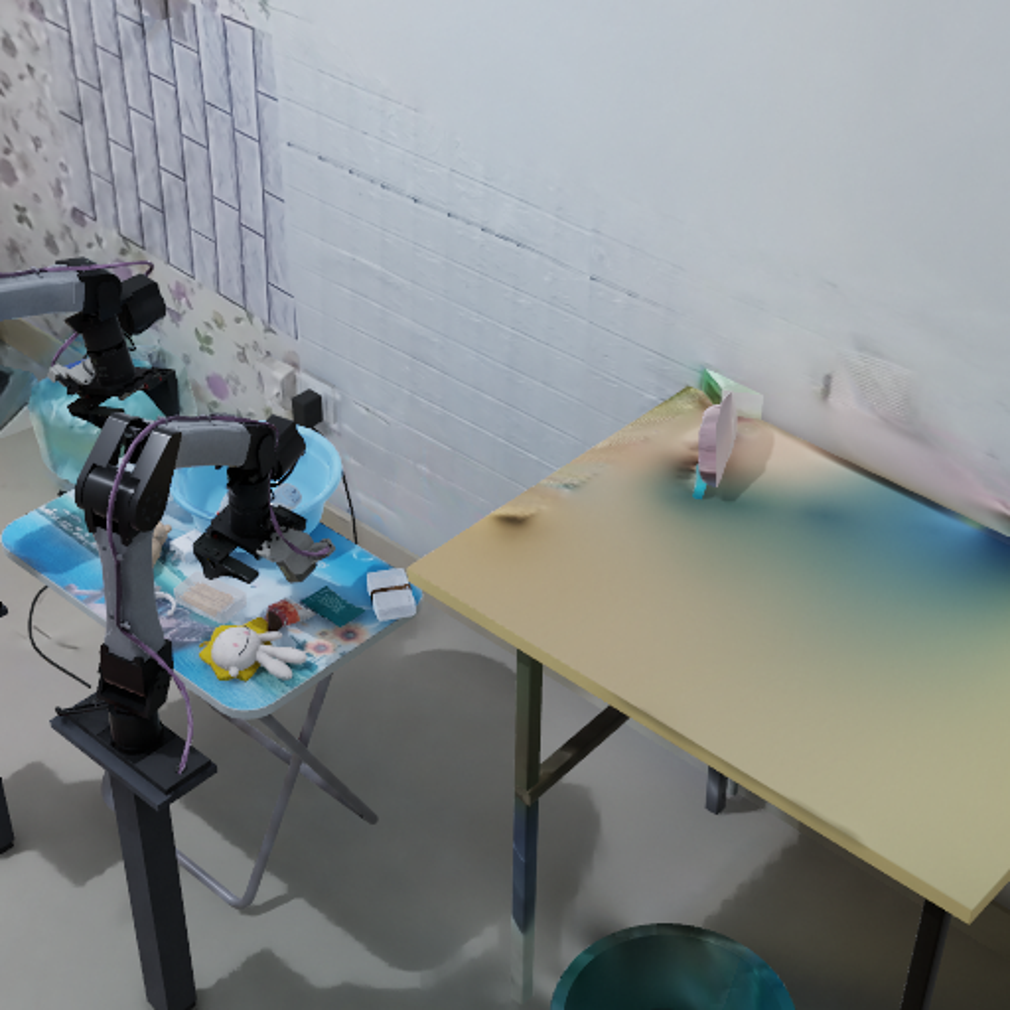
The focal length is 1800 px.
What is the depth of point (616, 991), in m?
2.636
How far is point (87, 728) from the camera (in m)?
2.349
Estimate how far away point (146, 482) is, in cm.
210.6
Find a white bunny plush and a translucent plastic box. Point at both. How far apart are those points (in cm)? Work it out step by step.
White bunny plush: pixel (241, 663), depth ≈ 245.3 cm
Translucent plastic box: pixel (395, 606), depth ≈ 255.3 cm
Gap in the image plane ≈ 21.7 cm
Depth gap = 255.3 - 245.3 = 10.0 cm
Straight-line distance = sqrt(gap in the image plane^2 + depth gap^2) = sqrt(21.7^2 + 10.0^2) = 23.9 cm
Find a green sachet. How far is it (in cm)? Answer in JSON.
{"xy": [320, 602], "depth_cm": 257.4}
